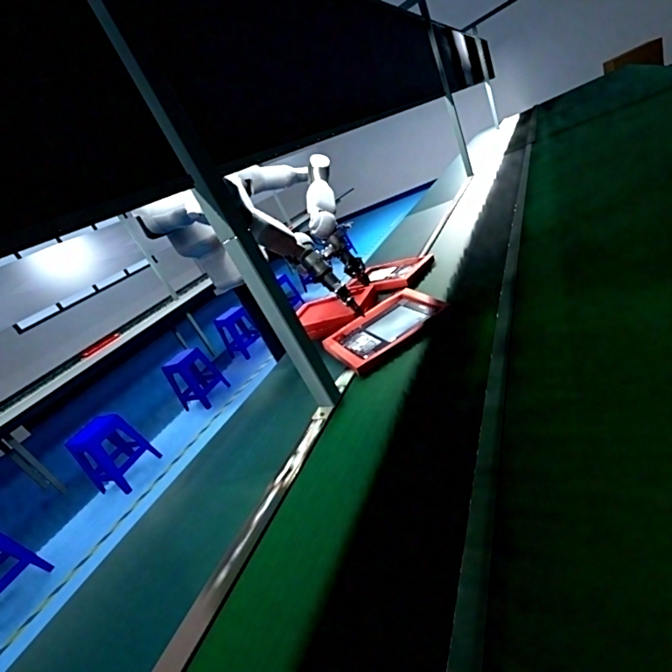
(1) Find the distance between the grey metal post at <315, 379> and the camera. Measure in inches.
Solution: Approx. 33 inches
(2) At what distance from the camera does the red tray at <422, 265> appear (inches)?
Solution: Approx. 54 inches
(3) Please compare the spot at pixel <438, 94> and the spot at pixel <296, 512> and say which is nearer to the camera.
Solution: The spot at pixel <296, 512>
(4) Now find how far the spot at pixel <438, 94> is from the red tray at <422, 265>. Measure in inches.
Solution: Approx. 61 inches
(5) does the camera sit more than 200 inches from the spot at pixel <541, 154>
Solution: No
